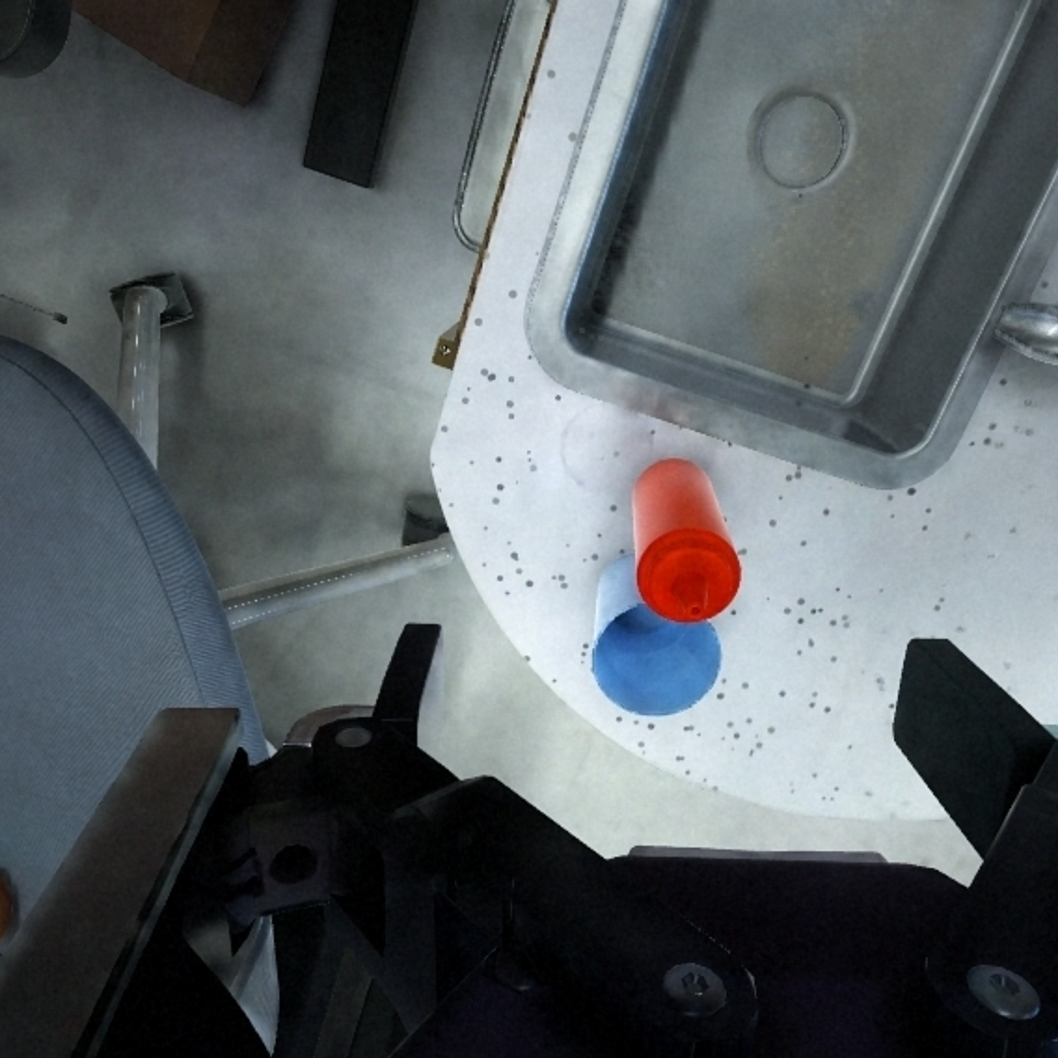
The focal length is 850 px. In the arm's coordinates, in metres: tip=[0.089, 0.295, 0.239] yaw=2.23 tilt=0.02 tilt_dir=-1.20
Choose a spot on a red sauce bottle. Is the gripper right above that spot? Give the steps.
Red sauce bottle: pixel (678, 494)
Where the gripper would land: (607, 429)
Offset right in the image ≈ 0.024 m
Offset up in the image ≈ -0.013 m
Image right, in the arm's axes = (cos(yaw), sin(yaw)) = (cos(2.23), sin(2.23)) = (-0.612, 0.790)
Image up, in the arm's axes = (-sin(yaw), cos(yaw)) = (-0.790, -0.612)
Move = offset right × image right + offset up × image up = 0.024 × (-0.612, 0.790) + (-0.013) × (-0.790, -0.612) = (-0.004, 0.027) m
Target = tip + move = (0.089, 0.295) + (-0.004, 0.027) = (0.085, 0.322) m
Length of the move = √((-0.004)² + 0.027²) = 0.027 m
Lined up (within 0.02 m)? 0.027 ≥ 0.02, so no
